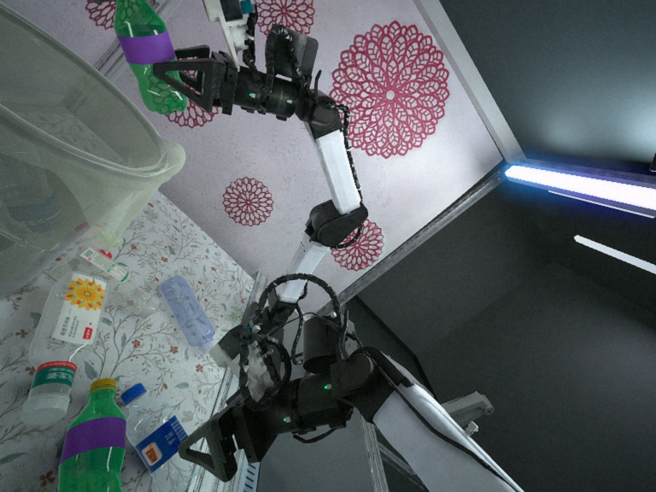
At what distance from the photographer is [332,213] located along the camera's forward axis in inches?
26.05

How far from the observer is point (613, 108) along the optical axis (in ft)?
2.01

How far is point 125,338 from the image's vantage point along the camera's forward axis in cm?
51.4

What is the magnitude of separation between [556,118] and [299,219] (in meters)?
0.79

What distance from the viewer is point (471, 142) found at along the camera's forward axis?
1.01m

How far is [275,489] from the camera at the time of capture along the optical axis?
54.9 cm

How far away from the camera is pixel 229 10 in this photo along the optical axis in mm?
391

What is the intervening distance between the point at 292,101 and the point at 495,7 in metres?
0.58

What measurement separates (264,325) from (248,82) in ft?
1.90

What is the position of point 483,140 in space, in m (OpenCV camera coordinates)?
(0.535, -0.362, 1.014)

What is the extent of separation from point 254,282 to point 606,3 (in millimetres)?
1041

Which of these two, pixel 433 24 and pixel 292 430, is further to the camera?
pixel 433 24

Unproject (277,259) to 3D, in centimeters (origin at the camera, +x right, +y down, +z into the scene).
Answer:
(-19.0, 5.0, 110.6)

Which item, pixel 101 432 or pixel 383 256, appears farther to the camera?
pixel 383 256

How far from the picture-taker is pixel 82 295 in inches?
17.06

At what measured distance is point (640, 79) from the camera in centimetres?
53.0

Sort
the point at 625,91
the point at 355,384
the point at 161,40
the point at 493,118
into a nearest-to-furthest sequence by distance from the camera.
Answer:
the point at 355,384 < the point at 161,40 < the point at 625,91 < the point at 493,118
